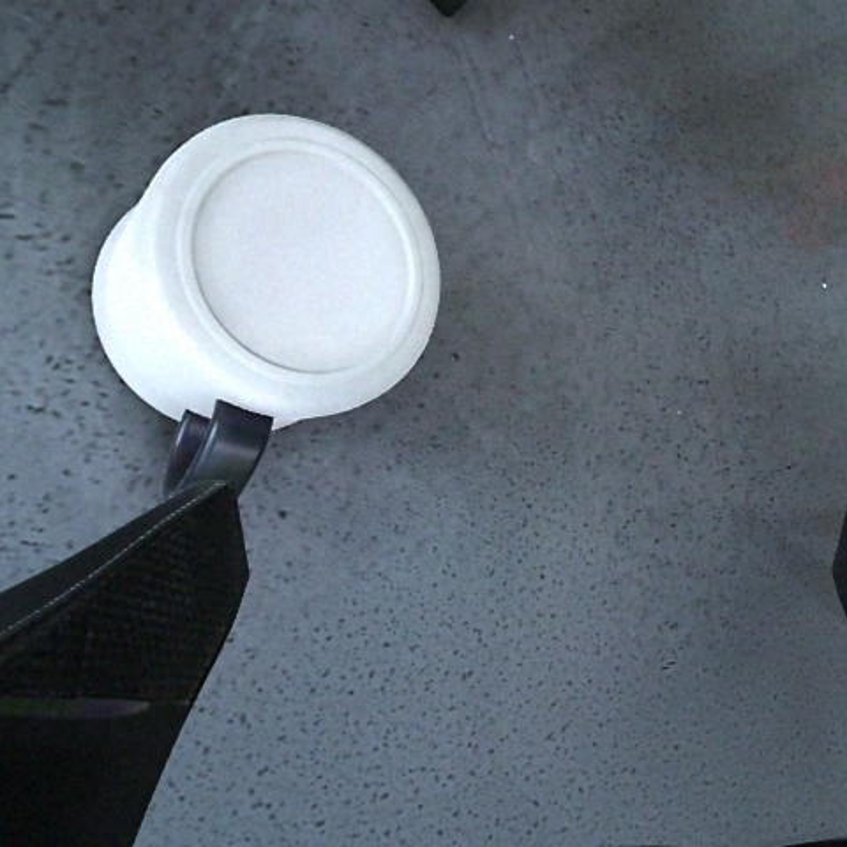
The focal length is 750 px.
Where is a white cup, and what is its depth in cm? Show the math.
Location: (269, 293)
Opposite edges: (159, 169), (334, 412)
Apparent span = sqrt((334 - 159)**2 + (412 - 169)**2) = 299 px
Physical span ~ 7.7 cm
Depth = focal length * physical span / apparent span = 750 * 7.7 / 299 = 19.3 cm
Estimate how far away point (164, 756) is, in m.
0.10
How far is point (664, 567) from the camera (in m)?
0.41
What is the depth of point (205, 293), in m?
0.20
